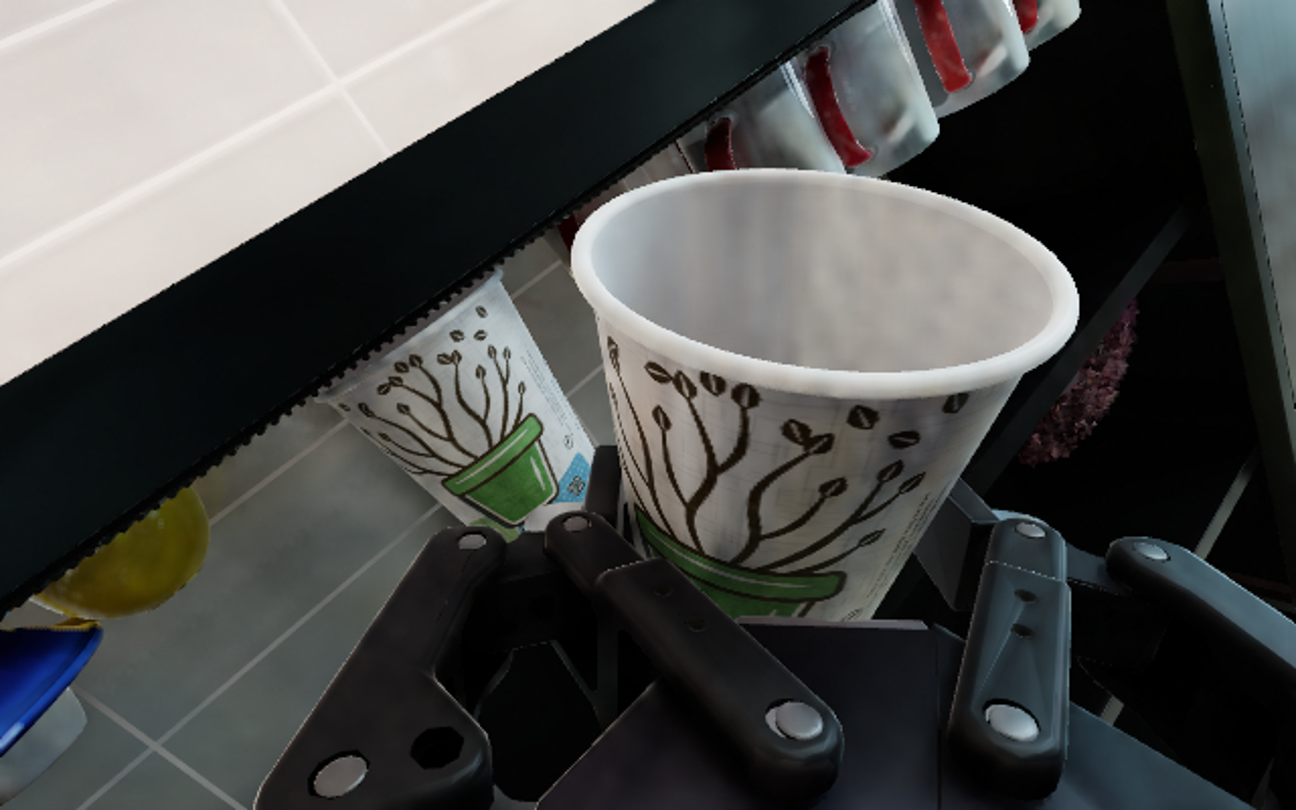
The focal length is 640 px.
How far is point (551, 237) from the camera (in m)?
0.527
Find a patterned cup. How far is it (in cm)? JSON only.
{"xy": [798, 296], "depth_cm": 16.8}
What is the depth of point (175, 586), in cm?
37.9
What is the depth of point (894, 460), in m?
0.100
